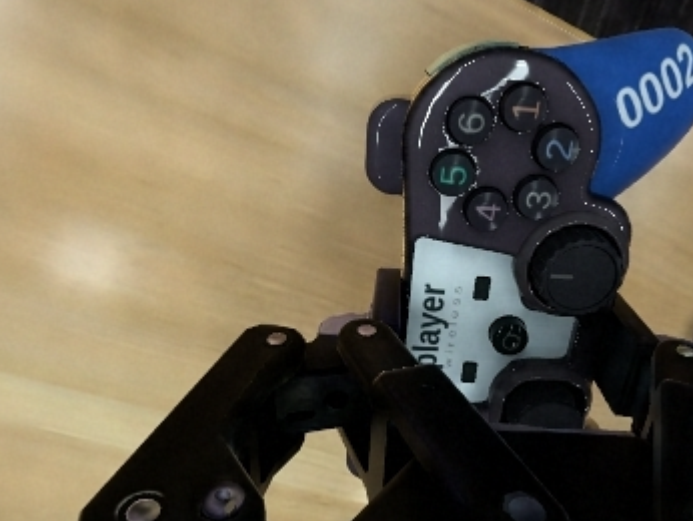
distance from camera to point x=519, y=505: 2.7in
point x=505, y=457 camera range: 3.1in
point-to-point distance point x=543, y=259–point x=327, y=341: 2.1in
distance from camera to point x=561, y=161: 4.9in
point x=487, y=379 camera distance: 6.1in
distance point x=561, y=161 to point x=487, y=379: 2.5in
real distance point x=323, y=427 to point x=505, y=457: 2.0in
